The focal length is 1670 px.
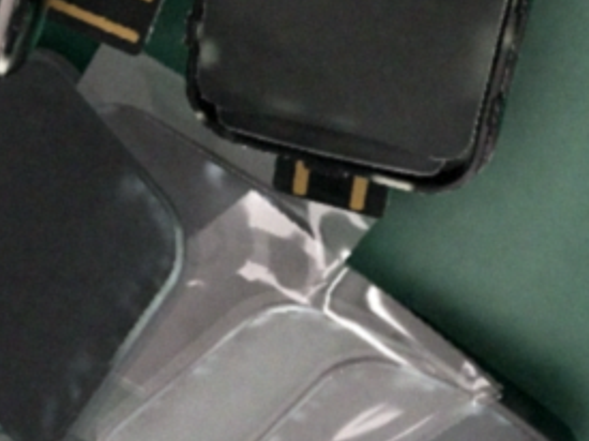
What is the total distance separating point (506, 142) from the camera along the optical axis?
0.605 ft

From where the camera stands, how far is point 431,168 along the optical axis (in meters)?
0.175

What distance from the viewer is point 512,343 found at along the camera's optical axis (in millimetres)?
202

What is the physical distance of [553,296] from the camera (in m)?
0.196

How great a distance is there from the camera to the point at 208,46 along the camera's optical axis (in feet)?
0.562

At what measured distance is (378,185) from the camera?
0.188 meters

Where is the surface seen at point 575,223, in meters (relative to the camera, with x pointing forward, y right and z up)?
(0.189, 0.032, 0.000)

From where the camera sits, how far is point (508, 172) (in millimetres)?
187

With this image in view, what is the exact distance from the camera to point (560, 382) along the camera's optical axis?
204 millimetres

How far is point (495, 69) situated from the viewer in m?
0.166
